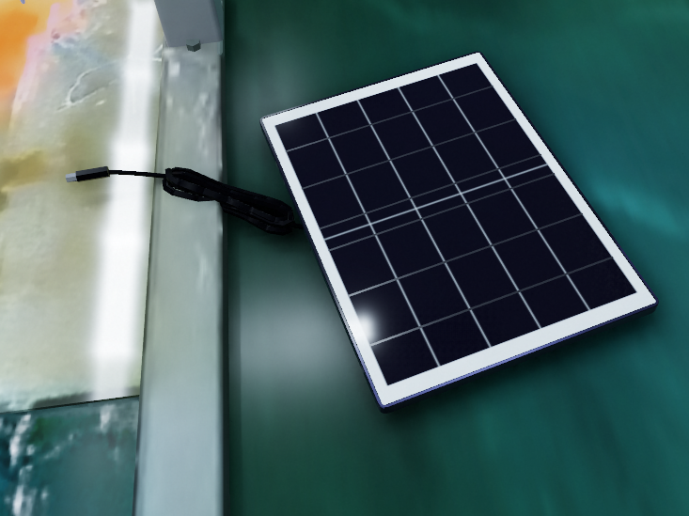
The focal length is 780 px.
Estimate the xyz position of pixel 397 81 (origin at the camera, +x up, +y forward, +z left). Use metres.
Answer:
(0.113, 0.498, -0.034)

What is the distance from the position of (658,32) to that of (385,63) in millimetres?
188

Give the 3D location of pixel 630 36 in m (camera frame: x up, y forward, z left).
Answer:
(0.152, 0.527, -0.195)

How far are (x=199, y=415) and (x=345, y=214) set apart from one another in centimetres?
13.7

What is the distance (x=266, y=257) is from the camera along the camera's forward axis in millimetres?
446

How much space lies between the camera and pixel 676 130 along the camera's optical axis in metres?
0.476

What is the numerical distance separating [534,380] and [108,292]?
0.755ft

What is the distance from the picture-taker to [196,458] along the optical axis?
0.365 m

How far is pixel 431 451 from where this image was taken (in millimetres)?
374

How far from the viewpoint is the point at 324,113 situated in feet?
1.598

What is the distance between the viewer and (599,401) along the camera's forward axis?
38.1 cm

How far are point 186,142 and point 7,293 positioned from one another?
0.441 ft

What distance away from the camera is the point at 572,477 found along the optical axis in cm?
36.2

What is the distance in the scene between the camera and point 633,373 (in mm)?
388

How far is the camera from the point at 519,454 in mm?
370

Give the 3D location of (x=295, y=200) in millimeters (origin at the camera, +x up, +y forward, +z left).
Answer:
(33, 452, 28)

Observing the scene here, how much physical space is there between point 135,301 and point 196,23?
0.663 feet

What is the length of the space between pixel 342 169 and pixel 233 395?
14.7 centimetres
